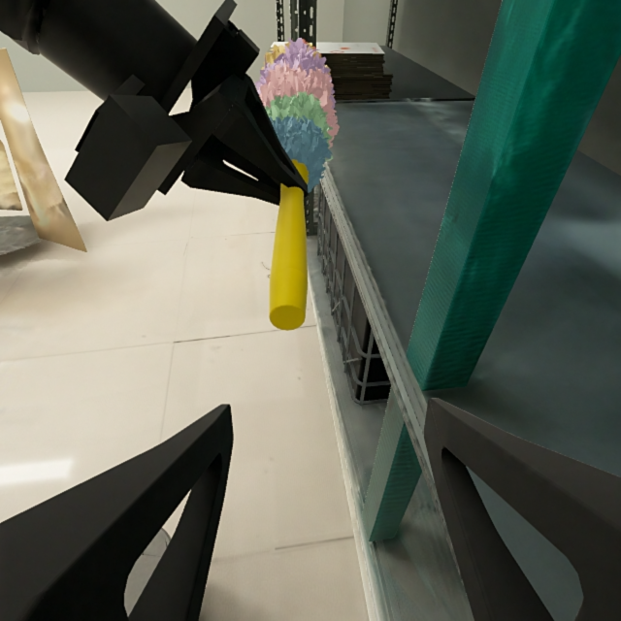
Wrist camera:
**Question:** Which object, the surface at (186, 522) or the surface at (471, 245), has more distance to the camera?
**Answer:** The surface at (471, 245).

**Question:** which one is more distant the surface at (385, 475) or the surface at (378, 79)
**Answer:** The surface at (378, 79).

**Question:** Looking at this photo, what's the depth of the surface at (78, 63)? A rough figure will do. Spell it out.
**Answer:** Eighteen centimetres.

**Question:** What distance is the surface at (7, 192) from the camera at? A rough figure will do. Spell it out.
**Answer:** One hundred thirty-four centimetres.

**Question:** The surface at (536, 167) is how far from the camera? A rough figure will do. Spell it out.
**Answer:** Twenty-two centimetres.

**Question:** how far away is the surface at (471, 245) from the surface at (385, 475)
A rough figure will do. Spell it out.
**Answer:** Thirty-six centimetres.

